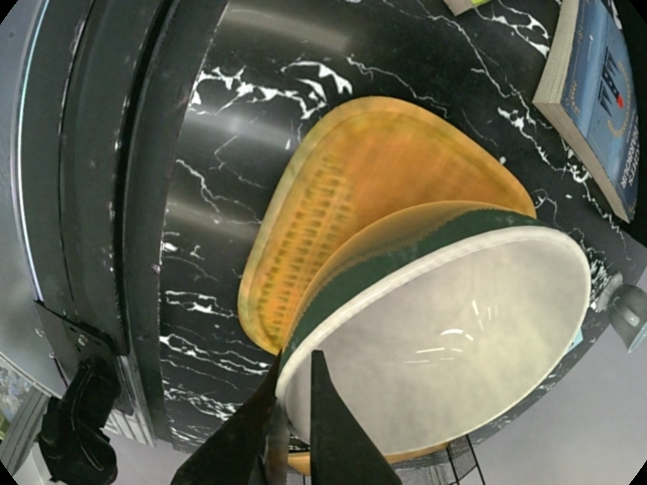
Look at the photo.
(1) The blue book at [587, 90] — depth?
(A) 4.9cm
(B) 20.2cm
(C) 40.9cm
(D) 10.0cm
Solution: D
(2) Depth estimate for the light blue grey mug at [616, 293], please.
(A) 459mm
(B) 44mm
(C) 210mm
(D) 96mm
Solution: C
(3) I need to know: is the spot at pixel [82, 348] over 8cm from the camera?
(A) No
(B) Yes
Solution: B
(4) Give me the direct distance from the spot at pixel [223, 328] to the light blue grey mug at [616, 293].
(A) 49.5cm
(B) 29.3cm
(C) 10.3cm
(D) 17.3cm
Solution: A
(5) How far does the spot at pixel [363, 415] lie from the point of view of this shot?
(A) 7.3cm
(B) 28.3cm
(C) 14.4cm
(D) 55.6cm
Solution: C
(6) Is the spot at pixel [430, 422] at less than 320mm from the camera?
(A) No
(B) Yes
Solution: B
